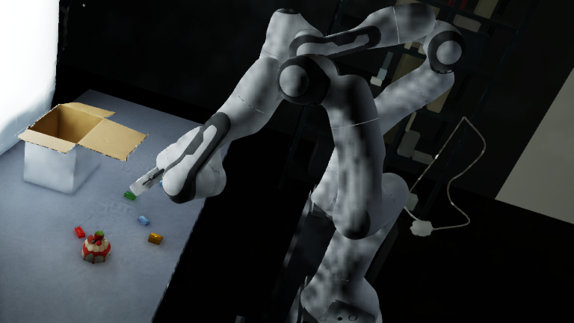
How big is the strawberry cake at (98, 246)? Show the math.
True span ≈ 6.9 cm
Edges: (82, 256), (108, 242)
Span in the image = sqrt((108 - 82)^2 + (256 - 242)^2) = 30 px
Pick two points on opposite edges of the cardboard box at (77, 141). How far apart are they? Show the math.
True span ≈ 21.6 cm
Edges: (56, 106), (94, 169)
Span in the image = sqrt((94 - 56)^2 + (169 - 106)^2) = 74 px
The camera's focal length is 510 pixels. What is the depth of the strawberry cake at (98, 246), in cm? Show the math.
Depth = focal length * true span / span in the image = 510 * 6.9 / 30 = 117.3 cm
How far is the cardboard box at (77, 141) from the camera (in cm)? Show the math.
Depth = focal length * true span / span in the image = 510 * 21.6 / 74 = 148.9 cm
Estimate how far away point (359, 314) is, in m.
1.26
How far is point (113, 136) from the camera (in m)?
1.44
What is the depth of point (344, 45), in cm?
141.1
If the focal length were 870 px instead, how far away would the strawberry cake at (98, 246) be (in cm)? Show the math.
Depth = focal length * true span / span in the image = 870 * 6.9 / 30 = 200.1 cm
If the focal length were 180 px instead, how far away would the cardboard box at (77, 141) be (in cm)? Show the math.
Depth = focal length * true span / span in the image = 180 * 21.6 / 74 = 52.5 cm
